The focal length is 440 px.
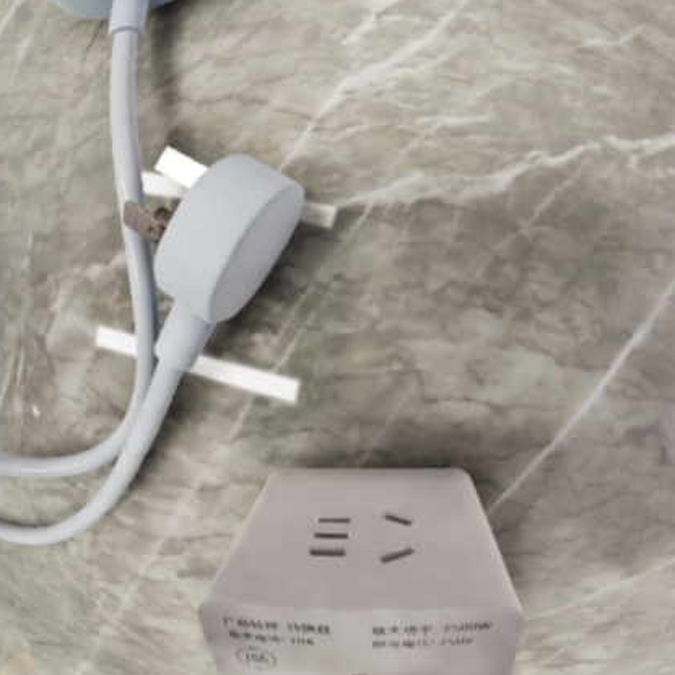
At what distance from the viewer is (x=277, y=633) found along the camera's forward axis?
0.212 ft

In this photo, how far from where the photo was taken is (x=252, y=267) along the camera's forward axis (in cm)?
9.7

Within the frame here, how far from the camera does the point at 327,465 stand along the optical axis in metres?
0.12

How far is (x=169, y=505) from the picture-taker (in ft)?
0.42

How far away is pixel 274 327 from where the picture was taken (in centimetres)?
11.7

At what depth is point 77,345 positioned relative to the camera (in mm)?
125

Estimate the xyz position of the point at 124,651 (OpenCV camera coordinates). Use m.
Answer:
(-0.104, 0.137, 0.147)

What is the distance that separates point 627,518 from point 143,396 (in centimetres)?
15.4

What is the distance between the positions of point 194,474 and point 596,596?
0.15 meters

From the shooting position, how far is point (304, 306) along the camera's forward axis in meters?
0.12

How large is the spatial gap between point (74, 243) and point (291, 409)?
0.286ft

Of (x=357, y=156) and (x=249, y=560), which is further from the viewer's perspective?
(x=357, y=156)

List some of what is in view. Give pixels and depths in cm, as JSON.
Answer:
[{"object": "white cube plug", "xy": [332, 563], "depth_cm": 7.6}, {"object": "light blue plug", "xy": [220, 256], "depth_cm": 8.0}]

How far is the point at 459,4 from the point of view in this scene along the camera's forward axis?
0.10 metres

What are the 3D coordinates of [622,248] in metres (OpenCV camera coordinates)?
(0.078, -0.027, 0.102)

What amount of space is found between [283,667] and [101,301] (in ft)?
0.36

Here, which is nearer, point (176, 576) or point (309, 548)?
point (309, 548)
